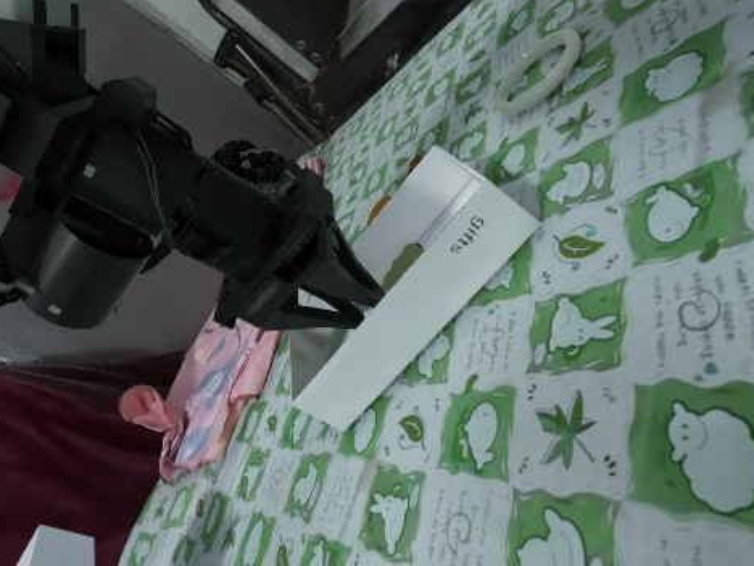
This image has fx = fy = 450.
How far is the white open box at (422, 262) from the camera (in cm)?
28.4
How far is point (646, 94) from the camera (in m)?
0.247
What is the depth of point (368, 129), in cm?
68.3
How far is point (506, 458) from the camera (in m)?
0.204
